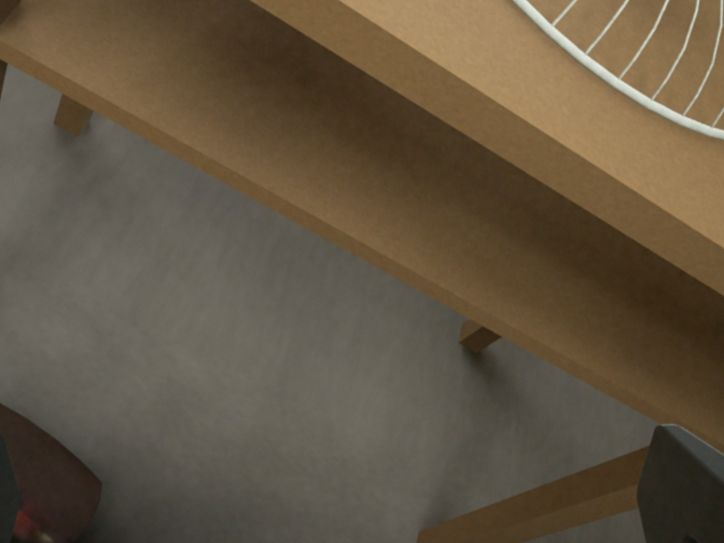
### Along the viewing direction, how far away is point (x=702, y=160)?
A. 6.4 in B. 31.3 in C. 10.9 in D. 18.5 in
D. 18.5 in

### Less than 52 in from the camera: is that where point (x=216, y=134) is?
A. Yes B. No
A. Yes

### Find which of point (x=692, y=150) and point (x=387, y=120) lies farther from the camera.
A. point (x=692, y=150) B. point (x=387, y=120)
B. point (x=387, y=120)

### Length of the straight line joining point (x=387, y=120) and point (x=695, y=373)?
A. 29.0 in B. 14.6 in C. 57.4 in
B. 14.6 in

### farther from camera: point (x=433, y=133) than point (x=688, y=497)?
A. No B. Yes
B. Yes

### Could you estimate how far point (x=695, y=373) is from the camera?
A. 56.8 in B. 211.9 in C. 29.4 in D. 109.7 in
C. 29.4 in

### In three-dimensional space, how far apart are point (x=216, y=134) and point (x=702, y=160)?
A. 13.3 in B. 6.9 in C. 25.9 in
A. 13.3 in

